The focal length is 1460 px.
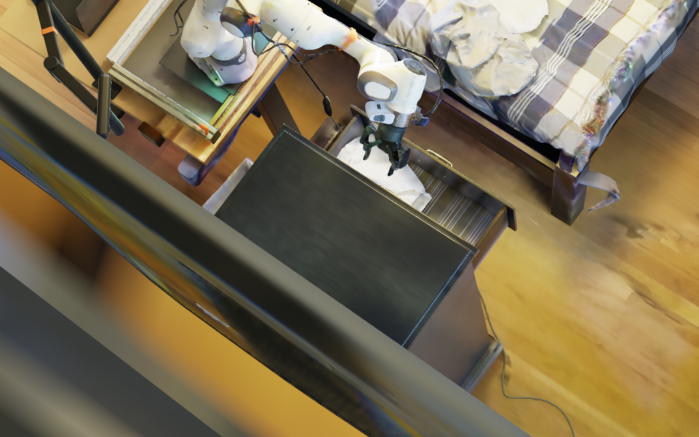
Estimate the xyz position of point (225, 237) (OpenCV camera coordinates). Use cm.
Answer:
(-24.8, 3.9, 291.2)

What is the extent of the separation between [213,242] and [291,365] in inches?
55.91

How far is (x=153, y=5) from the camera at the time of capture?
464.6 cm

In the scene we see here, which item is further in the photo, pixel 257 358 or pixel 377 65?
pixel 257 358

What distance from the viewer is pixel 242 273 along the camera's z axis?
3.270 metres

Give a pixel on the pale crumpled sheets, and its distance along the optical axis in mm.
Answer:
(486, 39), 4615 mm

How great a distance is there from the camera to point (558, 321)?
5059mm

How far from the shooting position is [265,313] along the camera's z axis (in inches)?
146.78

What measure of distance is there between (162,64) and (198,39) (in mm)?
456

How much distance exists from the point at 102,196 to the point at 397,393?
1.050 m

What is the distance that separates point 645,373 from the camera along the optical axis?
4958mm

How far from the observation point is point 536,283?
511.3 centimetres

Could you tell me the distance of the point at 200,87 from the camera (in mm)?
4519

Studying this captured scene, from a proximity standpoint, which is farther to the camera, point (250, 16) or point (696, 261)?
point (696, 261)

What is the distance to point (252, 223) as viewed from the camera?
406.4cm

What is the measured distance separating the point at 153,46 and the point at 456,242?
4.239 feet

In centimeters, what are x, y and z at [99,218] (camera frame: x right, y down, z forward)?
(-77.3, 0.1, 450.1)
